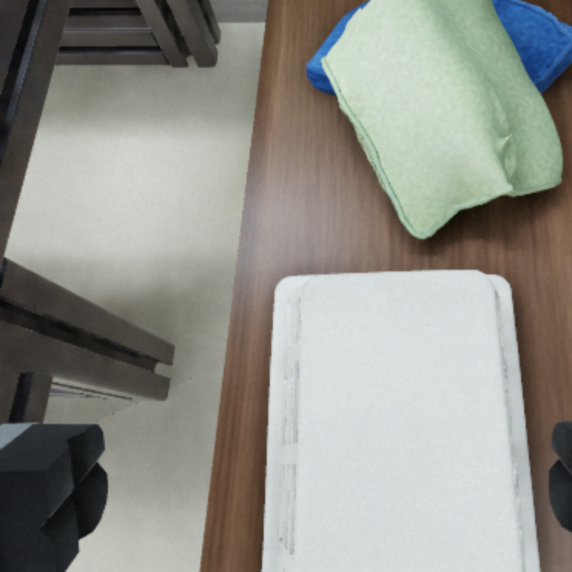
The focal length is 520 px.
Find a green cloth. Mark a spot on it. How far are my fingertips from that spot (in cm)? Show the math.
Where the fingertips would meet: pixel (331, 456), depth ~ 9.2 cm
Green cloth: pixel (494, 125), depth ~ 21.0 cm
Forward = object depth - fingertip depth = 21.0 - 9.2 = 11.8 cm
Right of the fingertips ~ 6.1 cm
Down from the fingertips ~ -9.3 cm
Total distance = sqrt(forward**2 + right**2 + down**2) = sqrt(11.8**2 + 6.1**2 + (-9.3)**2) = 16.2 cm
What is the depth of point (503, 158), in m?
0.214
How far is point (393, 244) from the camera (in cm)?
23.8
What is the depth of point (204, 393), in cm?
35.0
